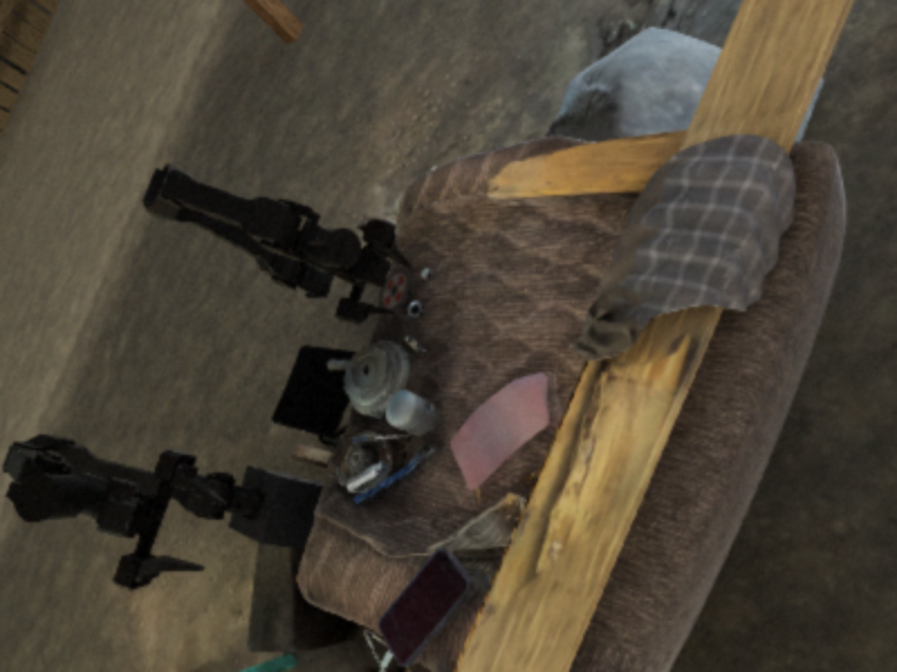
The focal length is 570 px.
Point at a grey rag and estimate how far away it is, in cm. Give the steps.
Location: (716, 191)
Edges: (625, 228), (762, 286)
Size in the image = √((762 - 625)² + (286 - 228)²) = 149 px
Actual size ≈ 16.4 cm
Distance from the camera = focal length · actual size / size in the image = 570 · 16.4 / 149 = 62.7 cm
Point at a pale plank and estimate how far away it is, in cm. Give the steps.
Location: (523, 635)
Edges: (520, 522), (614, 562)
Size in the image = √((614 - 520)² + (562 - 522)²) = 102 px
Actual size ≈ 11.9 cm
Distance from the camera = focal length · actual size / size in the image = 570 · 11.9 / 102 = 66.5 cm
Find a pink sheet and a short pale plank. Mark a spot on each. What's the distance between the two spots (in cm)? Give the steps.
Pink sheet: pixel (523, 408), depth ≈ 83.0 cm
Short pale plank: pixel (615, 182), depth ≈ 76.6 cm
Gap in the image plane ≈ 32.6 cm
Depth gap = 83.0 - 76.6 = 6.4 cm
Total distance = √(gap in the image plane² + depth gap²) = √(32.6² + 6.4²) = 33.2 cm
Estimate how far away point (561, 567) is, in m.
0.638
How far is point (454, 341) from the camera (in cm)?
97.7
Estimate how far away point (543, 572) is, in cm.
65.0
